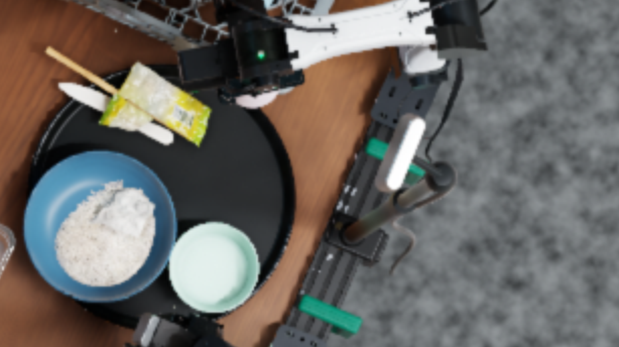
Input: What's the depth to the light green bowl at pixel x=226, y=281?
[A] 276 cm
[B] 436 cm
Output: [B]
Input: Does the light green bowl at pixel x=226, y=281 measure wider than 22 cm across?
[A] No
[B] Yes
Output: [A]
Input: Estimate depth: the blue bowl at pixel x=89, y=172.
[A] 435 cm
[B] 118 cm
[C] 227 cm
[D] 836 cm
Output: [A]
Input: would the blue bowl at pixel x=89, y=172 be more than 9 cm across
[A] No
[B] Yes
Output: [B]
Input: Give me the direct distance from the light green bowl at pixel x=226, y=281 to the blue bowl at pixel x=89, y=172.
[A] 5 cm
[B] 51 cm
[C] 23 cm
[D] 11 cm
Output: [C]
